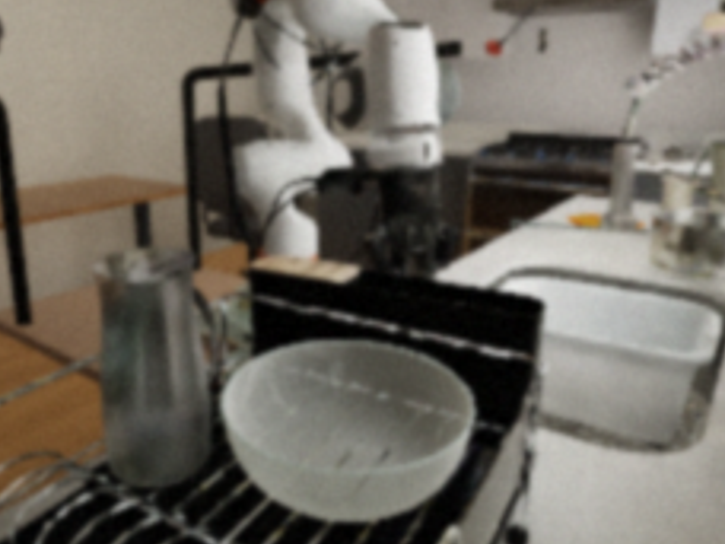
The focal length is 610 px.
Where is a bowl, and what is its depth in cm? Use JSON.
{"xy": [290, 418], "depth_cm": 51.9}
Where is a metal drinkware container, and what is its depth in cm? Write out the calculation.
Location: (154, 437)
Opposite edges: (152, 248), (167, 483)
Size in pixels = sqrt((167 - 152)^2 + (483 - 248)^2) = 235 px
Actual size: about 17.7 cm
Depth = focal length * actual size / size in pixels = 610 * 17.7 / 235 = 45.9 cm
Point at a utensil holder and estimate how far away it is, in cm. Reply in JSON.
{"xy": [408, 306], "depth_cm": 56.9}
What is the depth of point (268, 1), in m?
1.063
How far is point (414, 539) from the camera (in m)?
0.443
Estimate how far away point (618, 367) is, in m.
1.018
